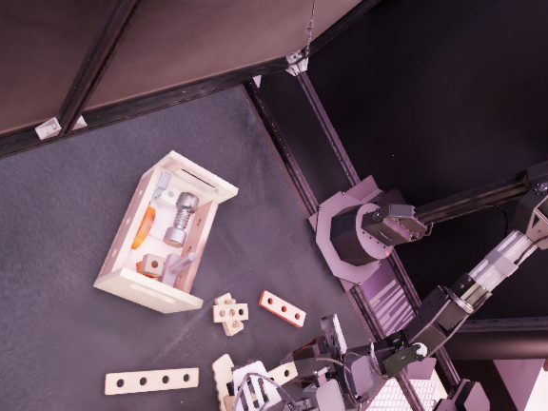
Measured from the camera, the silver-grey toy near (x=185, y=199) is 0.699 m away.
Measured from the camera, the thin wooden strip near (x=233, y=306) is 0.743 m away.
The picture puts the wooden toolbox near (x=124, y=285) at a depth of 0.576 m.
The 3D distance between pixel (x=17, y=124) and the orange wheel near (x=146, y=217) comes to 0.218 m.
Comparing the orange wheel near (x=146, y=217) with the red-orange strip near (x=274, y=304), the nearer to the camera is the orange wheel.
